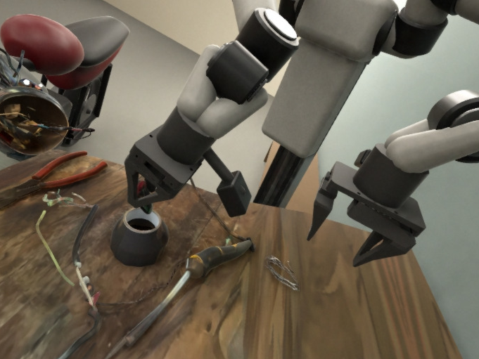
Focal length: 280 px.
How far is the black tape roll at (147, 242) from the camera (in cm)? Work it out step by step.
Actual size ≈ 7.8 cm
Edge pixels: (111, 232), (167, 243)
Apparent size = √((167 − 111)² + (243 − 232)²) = 57 px
Distance = focal length × actual size / apparent size = 280 × 7.8 / 57 = 38.3 cm
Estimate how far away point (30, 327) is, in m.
0.292
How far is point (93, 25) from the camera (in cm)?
156.6
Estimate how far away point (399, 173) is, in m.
0.269
